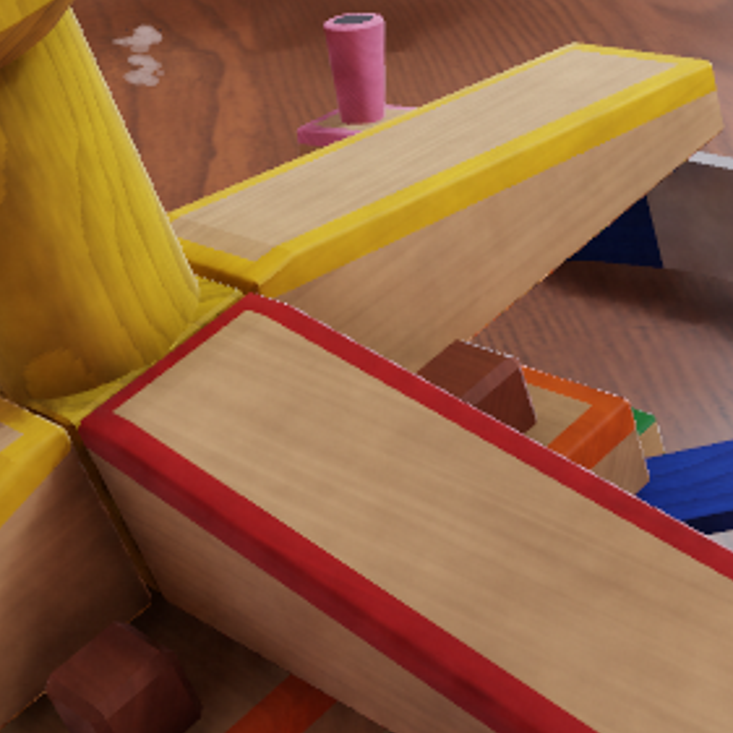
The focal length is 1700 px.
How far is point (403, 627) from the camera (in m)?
0.18
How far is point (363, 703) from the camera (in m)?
0.20
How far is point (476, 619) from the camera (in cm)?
18.0
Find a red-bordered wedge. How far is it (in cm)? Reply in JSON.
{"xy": [408, 624], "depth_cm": 18.1}
